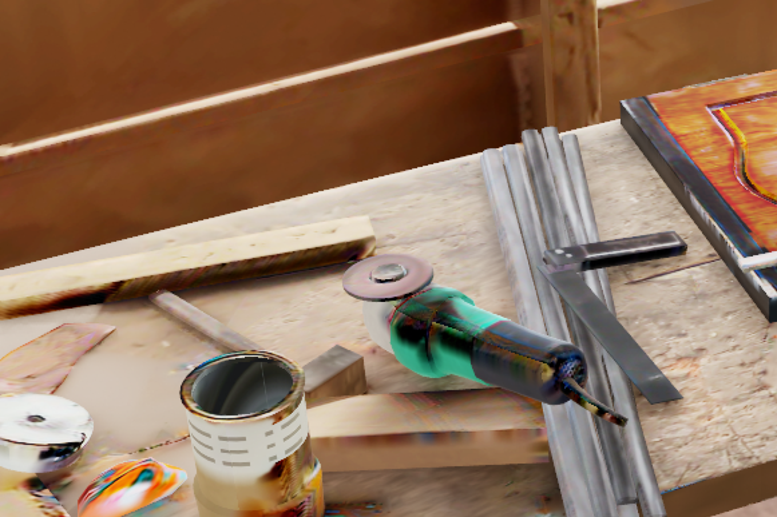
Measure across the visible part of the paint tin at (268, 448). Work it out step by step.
Actual size: about 9.8 cm
Opposite edges: (195, 461), (310, 441)
Size in the image = sqrt((310 - 195)^2 + (461 - 441)^2) = 117 px
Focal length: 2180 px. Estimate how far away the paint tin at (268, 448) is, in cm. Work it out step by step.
Distance from the camera = focal length * actual size / size in the image = 2180 * 9.8 / 117 = 182.6 cm
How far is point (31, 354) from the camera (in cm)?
214.2
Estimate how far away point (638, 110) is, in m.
2.398
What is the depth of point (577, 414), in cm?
195.8
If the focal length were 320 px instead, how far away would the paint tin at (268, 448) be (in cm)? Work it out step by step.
Distance from the camera = focal length * actual size / size in the image = 320 * 9.8 / 117 = 26.8 cm
